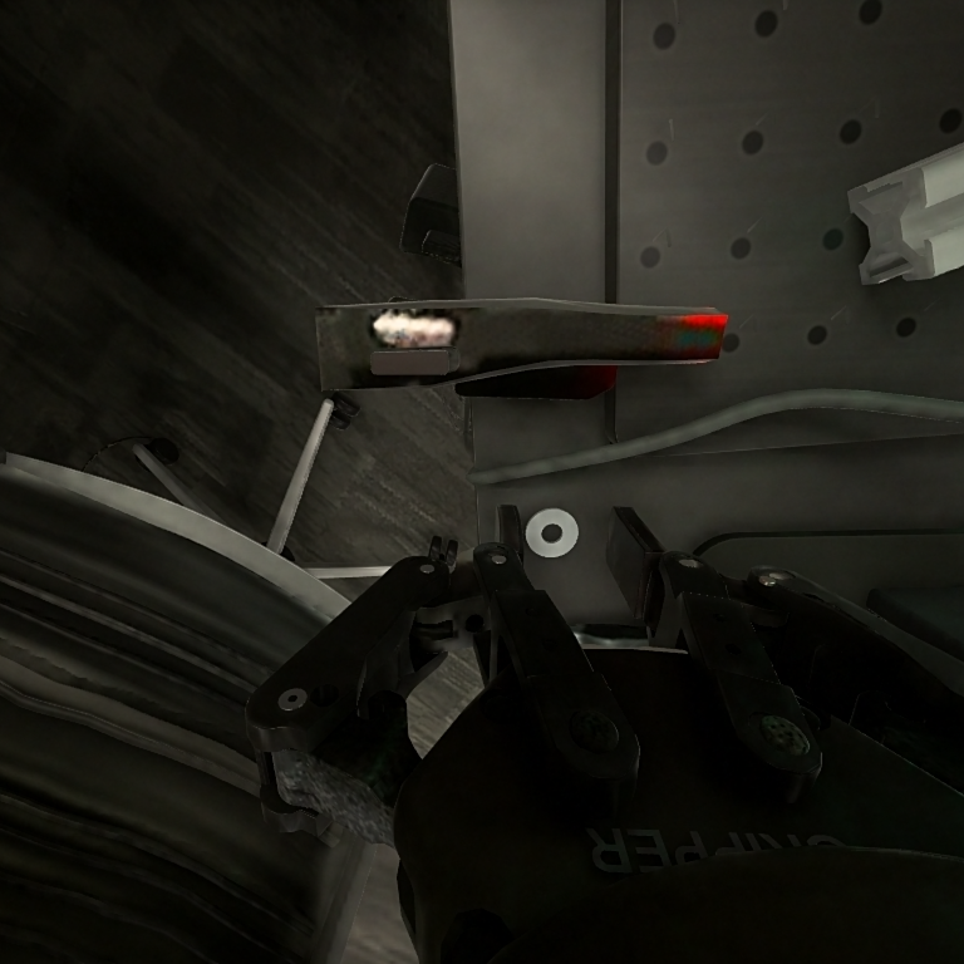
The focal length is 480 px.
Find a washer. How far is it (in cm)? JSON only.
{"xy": [559, 515], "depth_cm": 17.3}
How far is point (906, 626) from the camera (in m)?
0.162
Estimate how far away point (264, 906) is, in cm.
31.3
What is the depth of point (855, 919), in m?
0.032
